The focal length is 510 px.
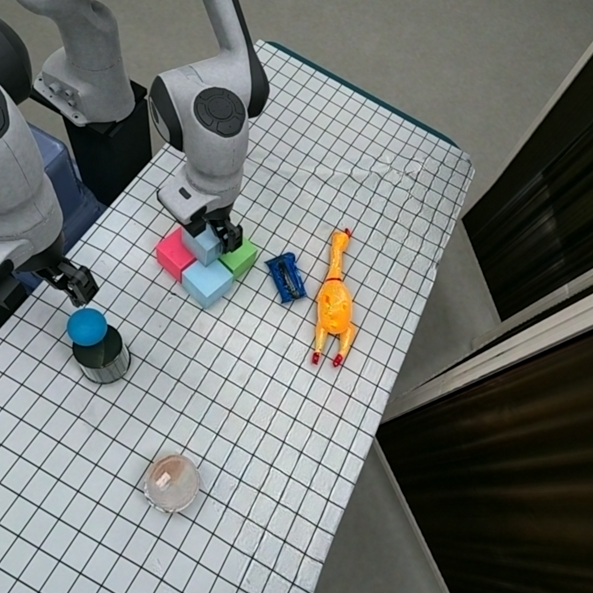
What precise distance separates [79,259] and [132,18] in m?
1.75

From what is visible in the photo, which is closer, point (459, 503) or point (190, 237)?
point (190, 237)

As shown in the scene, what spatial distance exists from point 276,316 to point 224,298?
0.373 ft

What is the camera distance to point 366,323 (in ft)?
3.57

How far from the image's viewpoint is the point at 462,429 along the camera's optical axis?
1091mm

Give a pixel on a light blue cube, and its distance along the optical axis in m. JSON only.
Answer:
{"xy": [217, 282], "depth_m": 0.977}

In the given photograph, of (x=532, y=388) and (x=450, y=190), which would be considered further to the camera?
(x=450, y=190)

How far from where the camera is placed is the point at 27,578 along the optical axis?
801mm

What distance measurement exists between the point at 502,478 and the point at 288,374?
0.47m

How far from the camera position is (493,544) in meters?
1.13

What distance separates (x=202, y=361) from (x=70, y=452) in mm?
273

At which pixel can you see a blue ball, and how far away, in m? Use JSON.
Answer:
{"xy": [90, 333], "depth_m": 0.811}

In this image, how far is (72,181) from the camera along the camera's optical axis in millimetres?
1167

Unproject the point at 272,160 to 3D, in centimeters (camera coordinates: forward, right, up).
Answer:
(120.1, -5.8, 32.6)

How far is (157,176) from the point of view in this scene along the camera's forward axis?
1.12 meters

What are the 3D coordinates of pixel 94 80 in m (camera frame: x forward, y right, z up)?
(1.035, -0.421, 0.450)

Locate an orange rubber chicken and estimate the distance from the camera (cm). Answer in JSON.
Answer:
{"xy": [330, 303], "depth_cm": 101.6}

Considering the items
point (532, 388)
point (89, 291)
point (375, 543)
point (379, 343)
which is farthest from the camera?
point (375, 543)

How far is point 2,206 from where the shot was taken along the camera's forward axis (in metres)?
0.43

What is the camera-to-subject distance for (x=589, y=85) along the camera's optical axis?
51.24 inches
